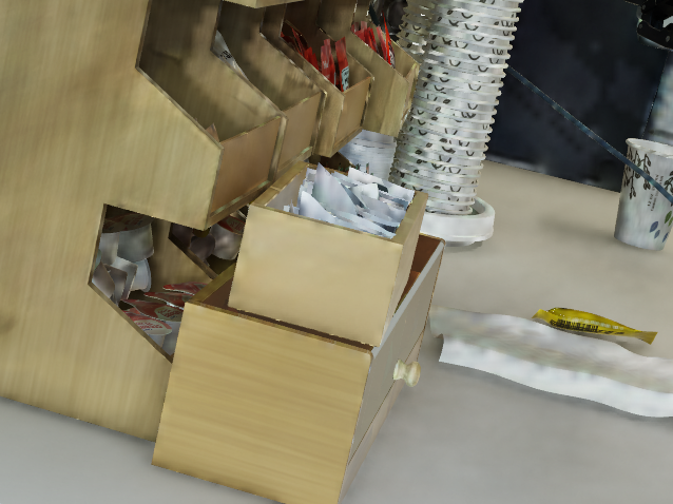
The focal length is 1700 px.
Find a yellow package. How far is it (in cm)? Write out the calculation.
Location: (591, 326)
Edges: (535, 313), (655, 334)
Size in the image = sqrt((655 - 535)^2 + (334 - 313)^2) = 122 px
Actual size ≈ 10.5 cm
Depth = focal length * actual size / size in the image = 1700 * 10.5 / 122 = 146.3 cm
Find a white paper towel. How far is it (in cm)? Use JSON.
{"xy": [646, 391], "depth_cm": 127.1}
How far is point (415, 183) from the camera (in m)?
1.703
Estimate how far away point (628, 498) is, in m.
1.092
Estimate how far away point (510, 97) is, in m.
2.302
